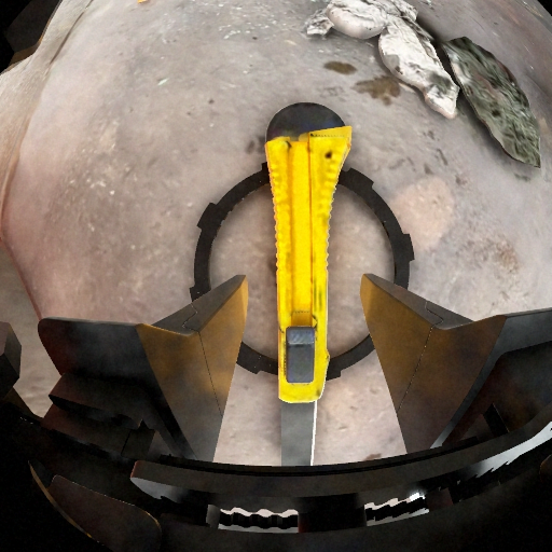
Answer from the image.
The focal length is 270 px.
<question>For this image, determine the depth of the yellow utility knife at pixel (318,142). No need to be exact.</question>
<answer>Measured from the camera, the yellow utility knife at pixel (318,142) is 12 cm away.</answer>
<question>what is distance of the black clutch plate at pixel (199,288) to the camera
No need to be exact.</question>
<answer>The photo places the black clutch plate at pixel (199,288) at a depth of 14 cm.</answer>
<question>Which is the more distant of point (319,485) and the white rag at pixel (356,18)?</question>
<answer>Given point (319,485) and the white rag at pixel (356,18), the farther one from the lens is the white rag at pixel (356,18).</answer>
<question>Depth estimate for point (322,119), please. No need to be exact.</question>
<answer>In this image, the depth of point (322,119) is roughly 12 cm.</answer>
<question>Estimate, in the real 3D scene, the distance from the white rag at pixel (356,18) to point (384,218). No need to be exact.</question>
<answer>Measured in 3D, the distance from the white rag at pixel (356,18) to point (384,218) is 13 cm.</answer>
